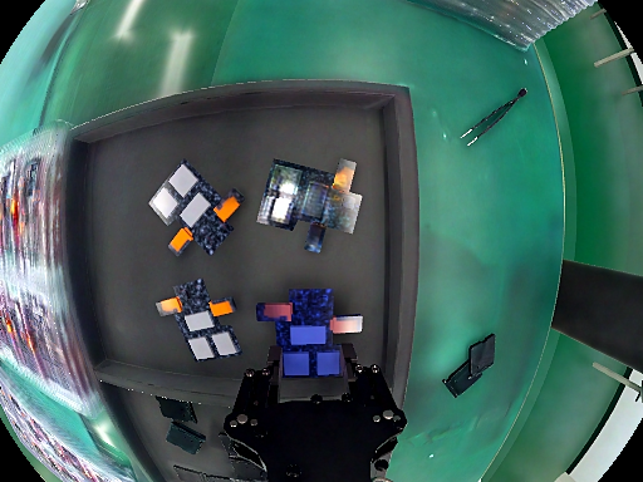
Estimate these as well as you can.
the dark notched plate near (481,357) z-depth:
209 mm
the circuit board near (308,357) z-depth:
165 mm
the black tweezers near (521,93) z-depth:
187 mm
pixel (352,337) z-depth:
194 mm
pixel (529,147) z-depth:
201 mm
